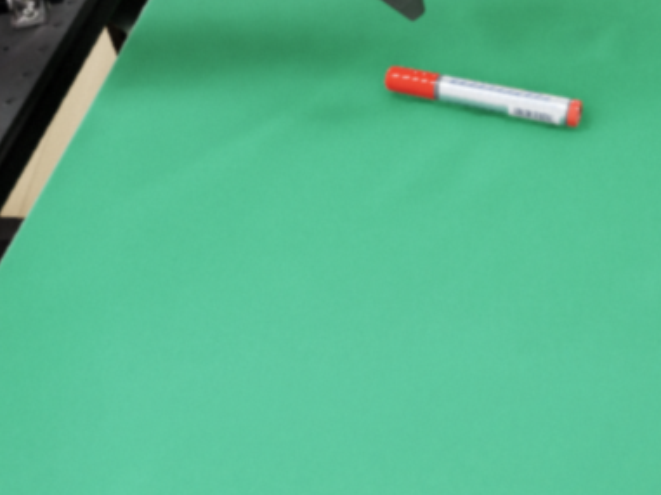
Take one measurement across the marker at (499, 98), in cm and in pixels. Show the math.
True size ~ 9.5 cm
Opposite edges: (433, 86), (581, 114)
Size in pixels = sqrt((581 - 433)**2 + (114 - 86)**2) = 151 px
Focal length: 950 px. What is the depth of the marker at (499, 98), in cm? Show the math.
Distance = focal length * true size / size in pixels = 950 * 9.5 / 151 = 59.8 cm
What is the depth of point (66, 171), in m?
0.620
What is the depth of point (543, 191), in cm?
55.4
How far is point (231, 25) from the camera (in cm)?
71.3
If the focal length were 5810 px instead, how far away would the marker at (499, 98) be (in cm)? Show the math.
Distance = focal length * true size / size in pixels = 5810 * 9.5 / 151 = 365.5 cm
